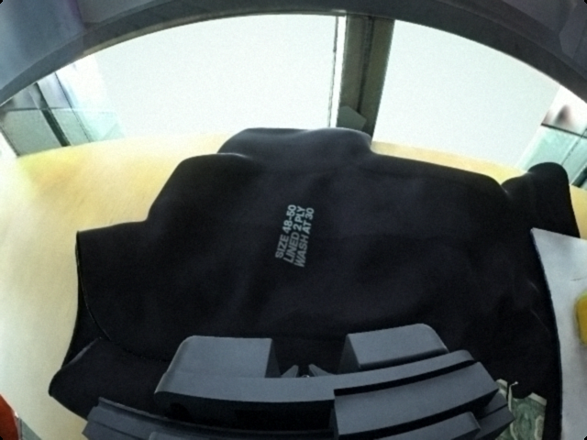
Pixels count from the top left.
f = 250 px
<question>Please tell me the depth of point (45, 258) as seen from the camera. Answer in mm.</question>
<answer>215 mm.</answer>
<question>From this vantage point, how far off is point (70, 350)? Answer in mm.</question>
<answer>144 mm.</answer>
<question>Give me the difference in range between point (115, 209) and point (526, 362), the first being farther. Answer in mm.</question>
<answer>128 mm.</answer>
